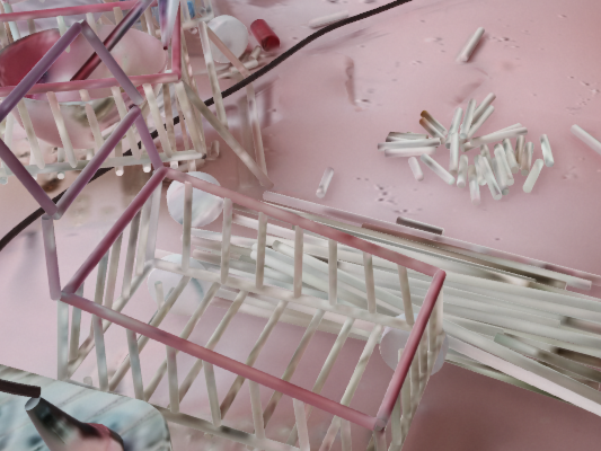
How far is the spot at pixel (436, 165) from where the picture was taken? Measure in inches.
28.2 inches
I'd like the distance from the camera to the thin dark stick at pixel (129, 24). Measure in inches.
27.5 inches
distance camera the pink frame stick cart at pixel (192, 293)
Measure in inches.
23.8 inches
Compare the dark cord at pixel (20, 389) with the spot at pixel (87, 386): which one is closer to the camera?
the dark cord at pixel (20, 389)
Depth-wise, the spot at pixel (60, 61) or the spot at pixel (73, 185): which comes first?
the spot at pixel (73, 185)
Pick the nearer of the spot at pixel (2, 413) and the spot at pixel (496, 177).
the spot at pixel (2, 413)
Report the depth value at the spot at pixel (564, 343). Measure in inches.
22.9 inches
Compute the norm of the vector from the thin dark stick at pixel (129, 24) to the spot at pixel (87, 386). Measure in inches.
10.1 inches
